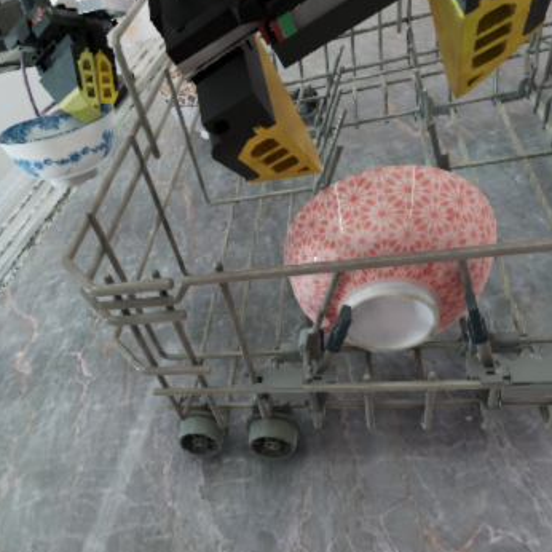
Query: Order the spot at column 431, row 265 and the spot at column 354, row 7 by distance to the camera: which is closest?
Result: The spot at column 354, row 7.
Query: For my depth test, please say which of the grey wire dish rack seen at column 267, row 433 and the spot at column 524, row 279 is the farther object.
Result: The spot at column 524, row 279.
Query: If you measured from the camera, how much farther would the spot at column 519, row 197 be than the spot at column 264, row 398?
Result: Approx. 0.204 m.
